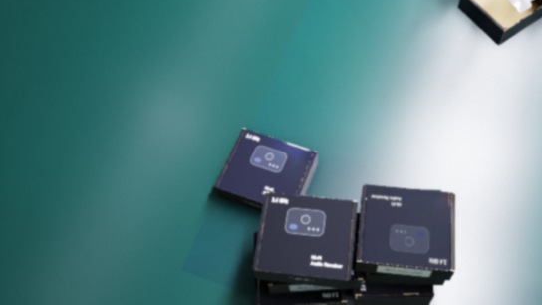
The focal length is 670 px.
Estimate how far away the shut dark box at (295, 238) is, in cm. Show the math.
Real size ≈ 10.6 cm
Edges: (258, 235), (353, 245)
Size in the image = √((353 − 258)² + (245 − 235)²) = 96 px
Depth = focal length × real size / size in the image = 670 × 10.6 / 96 = 74.0 cm
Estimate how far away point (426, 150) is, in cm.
91.0
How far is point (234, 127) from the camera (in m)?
0.929
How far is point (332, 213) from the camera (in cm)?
75.1
